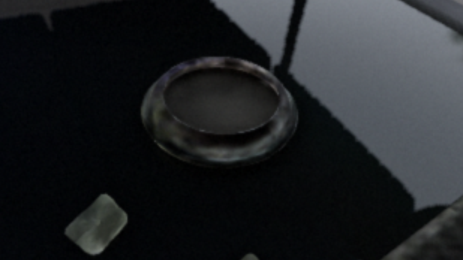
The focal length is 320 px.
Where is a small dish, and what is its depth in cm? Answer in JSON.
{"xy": [219, 111], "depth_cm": 25.1}
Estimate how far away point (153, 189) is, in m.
0.202
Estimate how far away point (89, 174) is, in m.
0.203
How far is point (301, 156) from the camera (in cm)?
23.8
